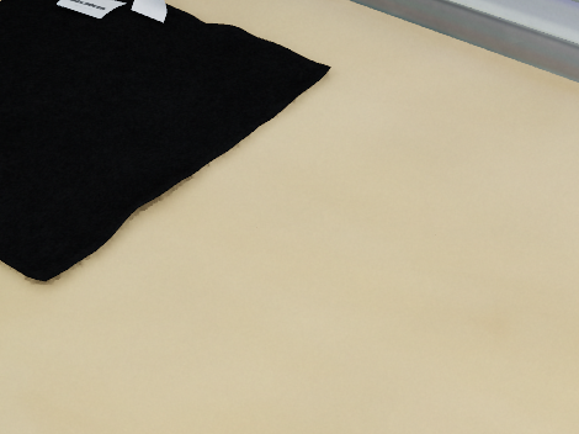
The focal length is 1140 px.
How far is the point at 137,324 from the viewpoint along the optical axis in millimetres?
701

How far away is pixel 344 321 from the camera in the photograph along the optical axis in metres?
0.703

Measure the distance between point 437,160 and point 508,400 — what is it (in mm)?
223

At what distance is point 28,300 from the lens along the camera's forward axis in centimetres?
71.8

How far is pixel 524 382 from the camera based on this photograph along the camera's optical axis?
2.180 ft

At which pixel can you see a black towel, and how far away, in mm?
[75, 126], 847 mm

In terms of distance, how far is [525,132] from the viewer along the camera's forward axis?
2.791 feet

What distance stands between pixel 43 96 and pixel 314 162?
8.72 inches

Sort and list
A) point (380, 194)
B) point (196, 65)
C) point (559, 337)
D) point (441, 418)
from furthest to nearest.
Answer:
point (196, 65) > point (380, 194) > point (559, 337) > point (441, 418)

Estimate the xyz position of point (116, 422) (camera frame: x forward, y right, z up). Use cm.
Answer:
(64.3, -9.7, -11.5)

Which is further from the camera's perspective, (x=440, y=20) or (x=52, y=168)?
(x=440, y=20)

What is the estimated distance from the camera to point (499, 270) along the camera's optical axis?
2.416ft

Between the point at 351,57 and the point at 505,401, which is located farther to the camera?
the point at 351,57

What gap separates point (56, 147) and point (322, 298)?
24.3 centimetres

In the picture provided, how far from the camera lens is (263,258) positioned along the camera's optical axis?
0.747 meters

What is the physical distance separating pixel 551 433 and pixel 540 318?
0.088m

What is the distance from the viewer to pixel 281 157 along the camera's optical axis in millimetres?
830

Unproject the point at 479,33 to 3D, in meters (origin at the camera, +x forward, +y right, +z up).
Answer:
(0.935, 0.156, 0.150)
